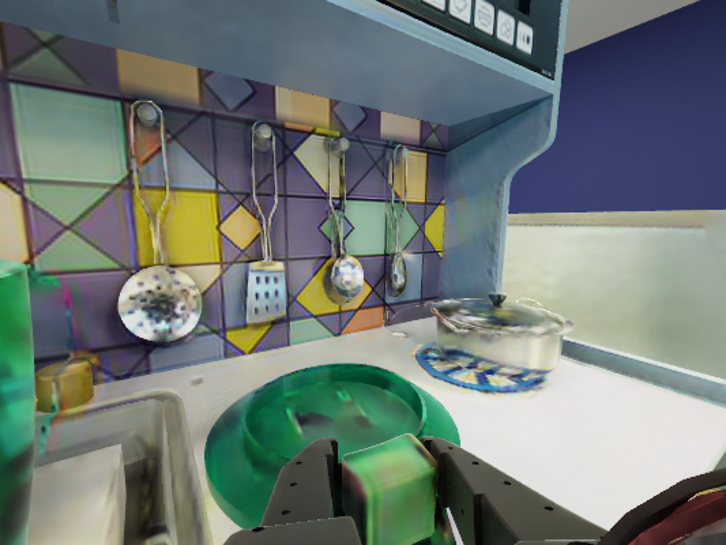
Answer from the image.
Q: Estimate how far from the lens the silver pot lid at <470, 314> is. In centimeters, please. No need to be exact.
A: 24 cm
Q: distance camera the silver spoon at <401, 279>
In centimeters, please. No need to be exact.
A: 32 cm
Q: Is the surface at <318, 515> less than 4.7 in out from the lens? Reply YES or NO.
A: YES
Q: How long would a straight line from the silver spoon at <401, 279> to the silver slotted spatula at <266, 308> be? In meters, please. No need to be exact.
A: 0.14 m
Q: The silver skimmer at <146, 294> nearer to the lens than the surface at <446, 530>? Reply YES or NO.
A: NO
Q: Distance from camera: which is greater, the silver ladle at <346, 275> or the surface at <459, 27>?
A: The silver ladle at <346, 275>
